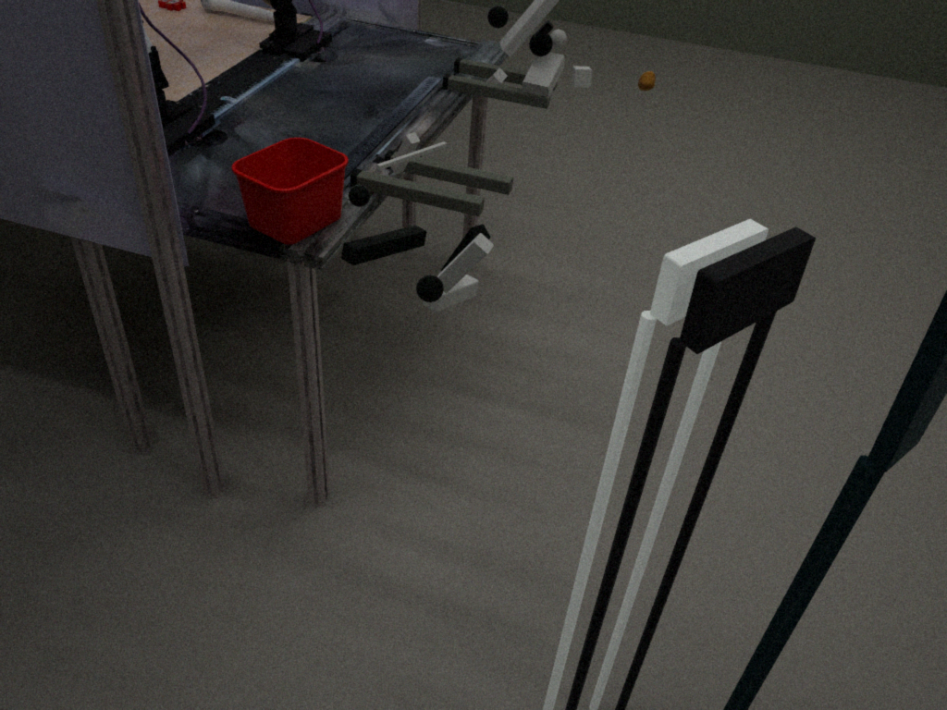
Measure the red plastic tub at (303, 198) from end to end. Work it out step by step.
Actual size ≈ 20.1 cm
Opposite edges: (246, 210), (344, 167)
Size in pixels = √((344 - 246)² + (210 - 167)²) = 107 px
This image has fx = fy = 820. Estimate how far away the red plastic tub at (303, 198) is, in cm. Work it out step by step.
Depth = focal length · actual size / size in pixels = 820 · 20.1 / 107 = 154.0 cm
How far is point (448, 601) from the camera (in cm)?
184.5
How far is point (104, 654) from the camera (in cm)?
169.4
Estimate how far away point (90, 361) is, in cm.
237.4
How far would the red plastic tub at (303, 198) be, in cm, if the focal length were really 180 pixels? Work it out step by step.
Depth = focal length · actual size / size in pixels = 180 · 20.1 / 107 = 33.8 cm
